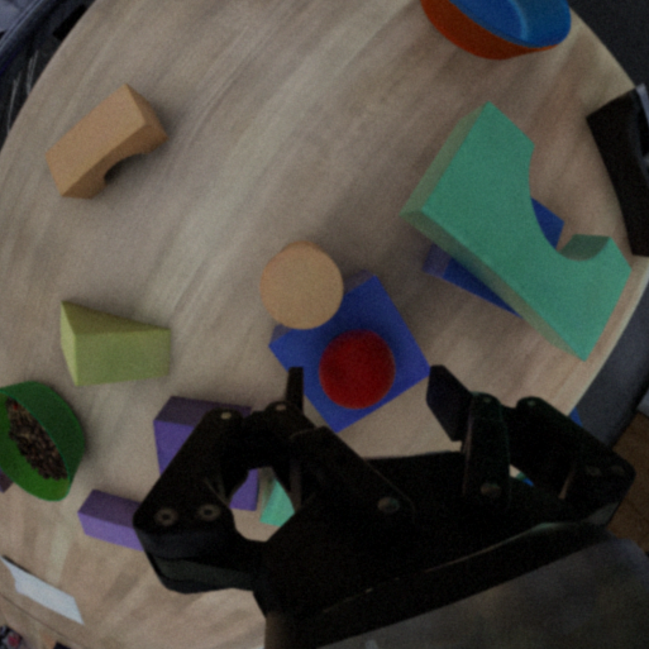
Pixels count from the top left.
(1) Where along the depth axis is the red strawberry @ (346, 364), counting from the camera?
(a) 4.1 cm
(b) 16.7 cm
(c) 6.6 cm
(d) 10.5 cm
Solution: b
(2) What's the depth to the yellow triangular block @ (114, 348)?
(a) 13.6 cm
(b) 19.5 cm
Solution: b
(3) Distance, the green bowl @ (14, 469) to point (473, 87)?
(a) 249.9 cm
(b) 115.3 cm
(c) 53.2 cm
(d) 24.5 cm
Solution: c
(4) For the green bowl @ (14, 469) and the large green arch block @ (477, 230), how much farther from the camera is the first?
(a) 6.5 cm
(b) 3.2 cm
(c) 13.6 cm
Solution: a
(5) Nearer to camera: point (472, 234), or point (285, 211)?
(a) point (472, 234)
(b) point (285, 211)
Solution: a
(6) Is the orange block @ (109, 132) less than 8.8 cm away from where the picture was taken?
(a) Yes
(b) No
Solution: b
